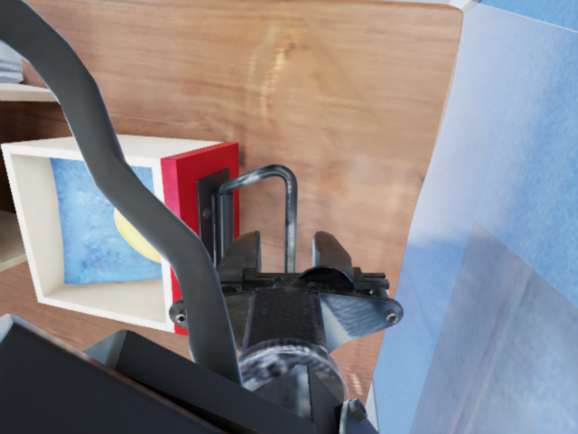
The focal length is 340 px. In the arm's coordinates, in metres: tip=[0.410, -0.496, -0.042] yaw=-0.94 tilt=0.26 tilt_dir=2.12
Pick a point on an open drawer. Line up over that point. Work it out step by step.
Open drawer: at (119, 303)
Where the gripper would land: (294, 238)
Gap right in the picture ≈ -0.120 m
Gap up in the picture ≈ -0.050 m
Picture right, in the arm's axes = (cos(yaw), sin(yaw)) = (cos(-0.94), sin(-0.94)) = (0.590, -0.808)
Picture up, in the arm's axes = (-sin(yaw), cos(yaw)) = (0.808, 0.590)
Move = gap right × picture right + gap up × picture up = -0.120 × (0.590, -0.808) + (-0.050) × (0.808, 0.590) = (-0.111, 0.067) m
Goal = tip + move = (0.410, -0.496) + (-0.111, 0.067) = (0.299, -0.429) m
Distance to move = √((-0.111)² + 0.067²) = 0.130 m
Lined up to begin with (within 0.02 m)? 0.130 ≥ 0.02, so no
